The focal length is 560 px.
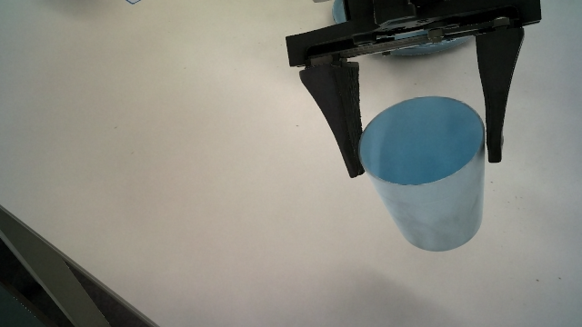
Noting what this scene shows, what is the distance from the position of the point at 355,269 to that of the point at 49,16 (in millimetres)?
593

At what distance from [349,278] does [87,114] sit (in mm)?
352

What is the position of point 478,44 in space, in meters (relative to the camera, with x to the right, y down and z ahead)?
(0.096, -0.061, 0.286)

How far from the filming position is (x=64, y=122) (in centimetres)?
60.4

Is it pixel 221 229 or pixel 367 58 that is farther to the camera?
pixel 367 58

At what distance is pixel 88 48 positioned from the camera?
0.704 metres

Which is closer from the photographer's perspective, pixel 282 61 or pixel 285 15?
pixel 282 61

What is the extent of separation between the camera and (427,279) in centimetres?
41.4

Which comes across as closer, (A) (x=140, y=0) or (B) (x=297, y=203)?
(B) (x=297, y=203)

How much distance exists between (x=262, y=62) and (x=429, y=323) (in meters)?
0.359

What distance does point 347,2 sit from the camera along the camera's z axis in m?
0.315

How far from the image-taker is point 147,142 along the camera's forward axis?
1.847 feet

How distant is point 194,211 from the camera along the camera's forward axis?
0.490m

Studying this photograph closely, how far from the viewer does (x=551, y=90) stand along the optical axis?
54.1cm

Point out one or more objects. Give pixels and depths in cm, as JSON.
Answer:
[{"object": "blue cup", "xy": [445, 164], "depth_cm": 38.4}]

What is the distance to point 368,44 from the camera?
12.99 inches

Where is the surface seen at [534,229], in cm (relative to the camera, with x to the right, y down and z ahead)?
(18.8, 5.1, 43.3)

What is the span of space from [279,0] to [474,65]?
27.6cm
